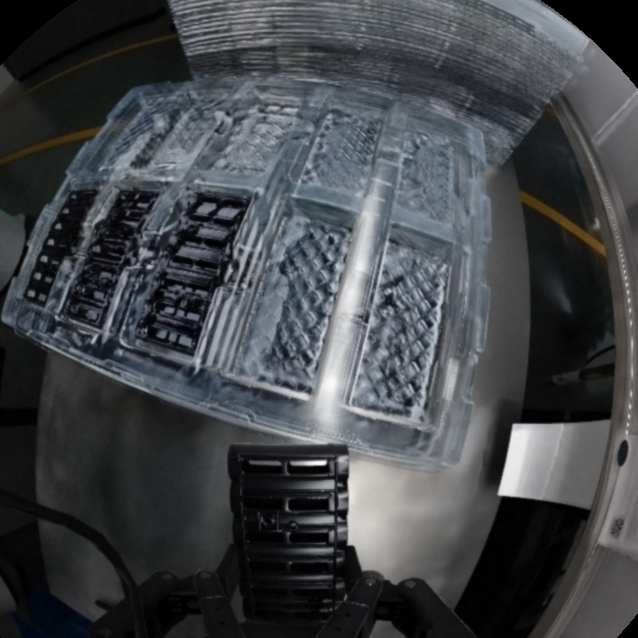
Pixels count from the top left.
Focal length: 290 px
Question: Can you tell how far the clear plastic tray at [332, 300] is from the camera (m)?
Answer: 0.245 metres

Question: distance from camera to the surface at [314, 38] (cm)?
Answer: 24.8 centimetres

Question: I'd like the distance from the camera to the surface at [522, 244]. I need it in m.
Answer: 0.391 metres

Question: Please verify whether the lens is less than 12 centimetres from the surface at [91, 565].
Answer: no

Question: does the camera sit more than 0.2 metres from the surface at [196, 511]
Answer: yes

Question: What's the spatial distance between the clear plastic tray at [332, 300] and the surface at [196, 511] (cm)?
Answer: 30.0 centimetres

